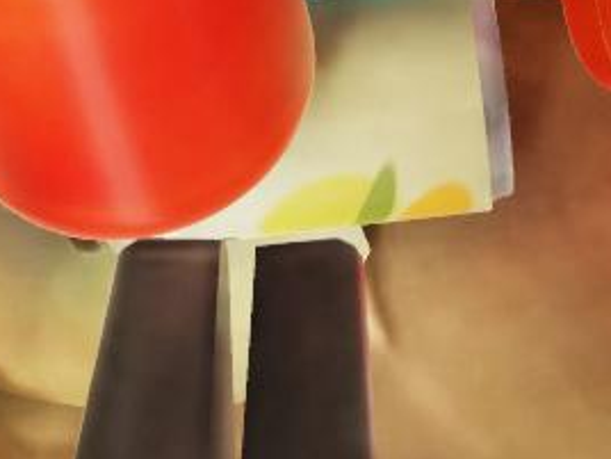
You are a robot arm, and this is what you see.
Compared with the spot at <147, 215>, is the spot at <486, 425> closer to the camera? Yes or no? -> No
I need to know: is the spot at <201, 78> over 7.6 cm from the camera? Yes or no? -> Yes
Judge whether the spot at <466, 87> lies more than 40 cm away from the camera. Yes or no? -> No
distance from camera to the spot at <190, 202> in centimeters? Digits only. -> 15.2
